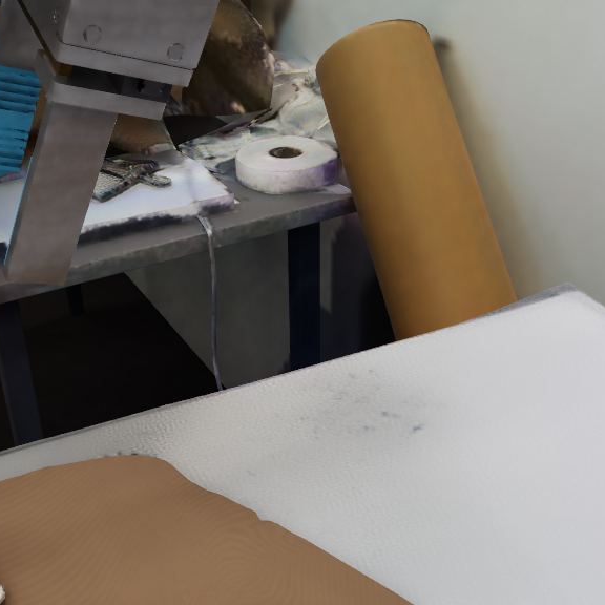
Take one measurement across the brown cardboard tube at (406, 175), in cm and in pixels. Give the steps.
Actual size ≈ 12.7 cm
Endpoints: (351, 194), (468, 156)
Size in the image = sqrt((468 - 351)^2 + (194 - 156)^2) = 123 px
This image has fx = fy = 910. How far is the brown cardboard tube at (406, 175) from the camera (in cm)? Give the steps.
Depth = focal length * actual size / size in the image = 910 * 12.7 / 123 = 94.0 cm
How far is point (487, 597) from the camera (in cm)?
43.0
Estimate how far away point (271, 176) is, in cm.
104.5
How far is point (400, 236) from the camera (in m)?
0.925
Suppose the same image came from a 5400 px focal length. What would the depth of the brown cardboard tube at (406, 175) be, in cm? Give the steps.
Depth = focal length * actual size / size in the image = 5400 * 12.7 / 123 = 557.6 cm
